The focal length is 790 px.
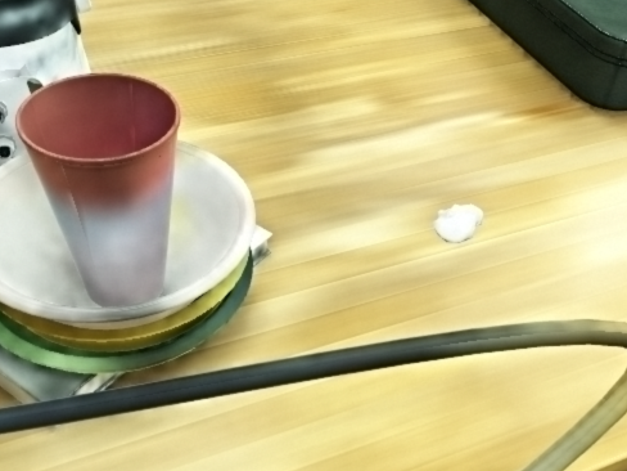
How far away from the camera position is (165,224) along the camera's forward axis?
47.1 centimetres

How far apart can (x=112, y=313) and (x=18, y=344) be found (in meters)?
0.09

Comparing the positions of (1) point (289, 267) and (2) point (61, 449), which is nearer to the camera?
(2) point (61, 449)

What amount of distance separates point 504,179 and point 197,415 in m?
0.35

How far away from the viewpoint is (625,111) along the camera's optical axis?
30.77 inches

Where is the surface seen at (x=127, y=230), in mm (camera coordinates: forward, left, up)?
(447, 104, 2)

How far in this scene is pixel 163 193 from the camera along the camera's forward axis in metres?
0.45

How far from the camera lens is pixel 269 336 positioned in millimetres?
530

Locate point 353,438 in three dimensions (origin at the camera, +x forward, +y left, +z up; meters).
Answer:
(0.471, -0.025, -0.124)

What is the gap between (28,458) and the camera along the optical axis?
0.45 metres

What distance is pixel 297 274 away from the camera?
1.897ft

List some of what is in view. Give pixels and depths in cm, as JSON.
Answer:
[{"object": "cup", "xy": [109, 236], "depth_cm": 44.6}, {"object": "dark green case", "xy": [604, 26], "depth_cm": 75.0}]

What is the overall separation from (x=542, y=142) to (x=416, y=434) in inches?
14.16

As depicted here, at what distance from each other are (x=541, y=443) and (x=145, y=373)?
254 millimetres

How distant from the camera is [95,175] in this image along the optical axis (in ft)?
1.35

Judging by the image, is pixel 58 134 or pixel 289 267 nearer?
pixel 58 134

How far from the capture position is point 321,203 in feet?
2.11
